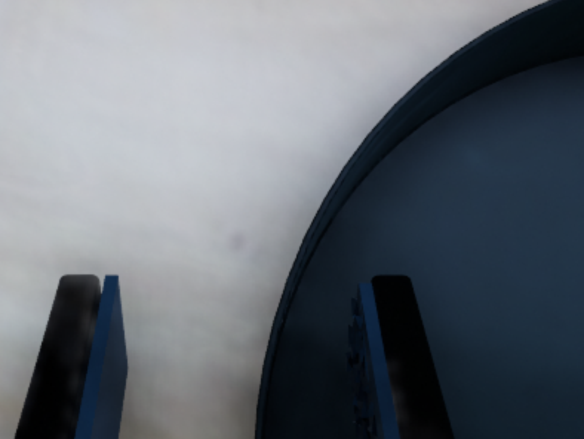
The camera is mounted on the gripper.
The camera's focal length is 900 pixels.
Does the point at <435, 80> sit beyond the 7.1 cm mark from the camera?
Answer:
yes
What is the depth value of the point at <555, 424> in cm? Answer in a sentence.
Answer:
That's 16.0 cm.
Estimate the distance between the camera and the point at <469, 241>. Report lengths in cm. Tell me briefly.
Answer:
16.5 cm from the camera.
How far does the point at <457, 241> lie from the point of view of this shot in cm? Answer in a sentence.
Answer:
It's 16.5 cm away.
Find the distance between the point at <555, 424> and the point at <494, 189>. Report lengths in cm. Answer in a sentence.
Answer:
That's roughly 4.3 cm.
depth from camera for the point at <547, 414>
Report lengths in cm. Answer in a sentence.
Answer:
I'd estimate 16.0 cm.
